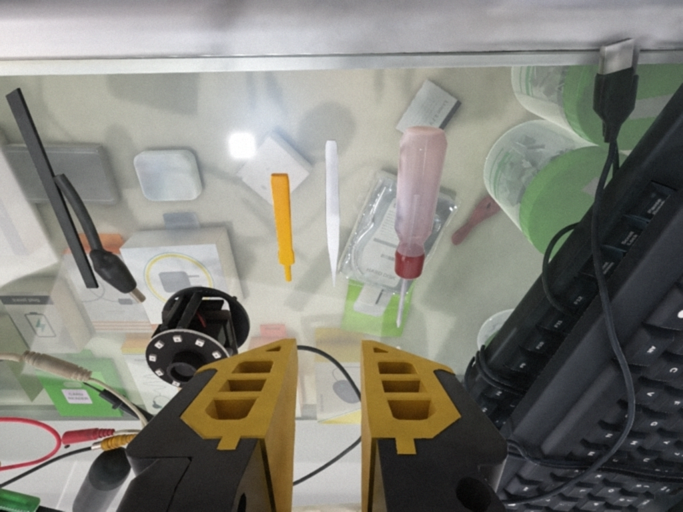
Operator: what depth is the point at (168, 54) at
Give it in centimeters. Tell me briefly.
Robot: Somewhere near 17.5 cm.
Operator: what depth is the black power plug at (119, 277) at
Give it in centimeters. Tell me briefly.
Robot: Somewhere near 22.5 cm.
Operator: what depth is the tweezers at (331, 151) at
Give it in centimeters. Tell me briefly.
Robot: Somewhere near 19.4 cm.
Operator: what depth is the black keyboard cable at (608, 165) at
Give it in centimeters. Tell me briefly.
Robot: Somewhere near 18.5 cm.
